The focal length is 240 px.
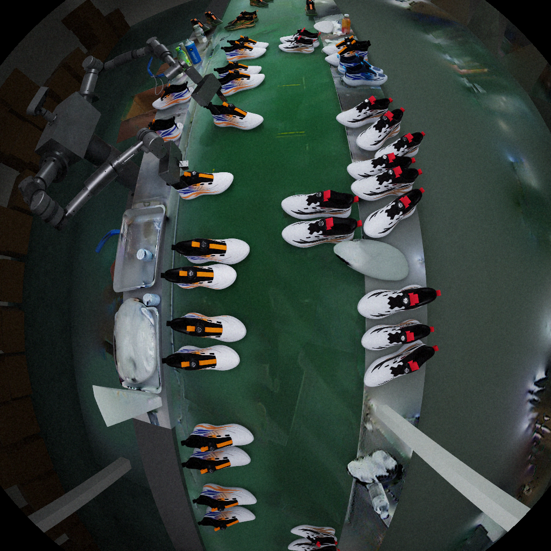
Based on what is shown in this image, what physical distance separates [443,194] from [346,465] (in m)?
1.94

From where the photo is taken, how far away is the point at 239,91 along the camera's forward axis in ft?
3.43

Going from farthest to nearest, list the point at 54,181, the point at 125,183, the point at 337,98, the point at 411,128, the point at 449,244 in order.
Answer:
the point at 411,128 → the point at 449,244 → the point at 125,183 → the point at 337,98 → the point at 54,181

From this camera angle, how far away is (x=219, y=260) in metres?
0.89

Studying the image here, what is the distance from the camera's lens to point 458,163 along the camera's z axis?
4.952ft

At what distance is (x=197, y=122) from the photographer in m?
1.05

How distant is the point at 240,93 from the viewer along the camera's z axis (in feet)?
3.43

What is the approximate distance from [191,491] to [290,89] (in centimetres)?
219.2

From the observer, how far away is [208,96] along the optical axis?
0.81 m

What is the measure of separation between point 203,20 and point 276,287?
8.374ft

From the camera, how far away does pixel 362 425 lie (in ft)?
2.43

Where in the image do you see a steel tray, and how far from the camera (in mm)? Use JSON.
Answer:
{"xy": [150, 233], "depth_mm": 949}

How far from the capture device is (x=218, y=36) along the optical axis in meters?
1.19

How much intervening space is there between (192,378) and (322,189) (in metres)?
0.95

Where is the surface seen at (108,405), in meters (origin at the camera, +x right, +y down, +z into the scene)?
(-0.532, 0.414, 0.549)

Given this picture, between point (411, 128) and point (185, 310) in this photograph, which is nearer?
point (185, 310)

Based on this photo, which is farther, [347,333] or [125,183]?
[125,183]

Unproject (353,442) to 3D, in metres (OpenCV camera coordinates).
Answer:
(0.319, 0.684, 0.775)
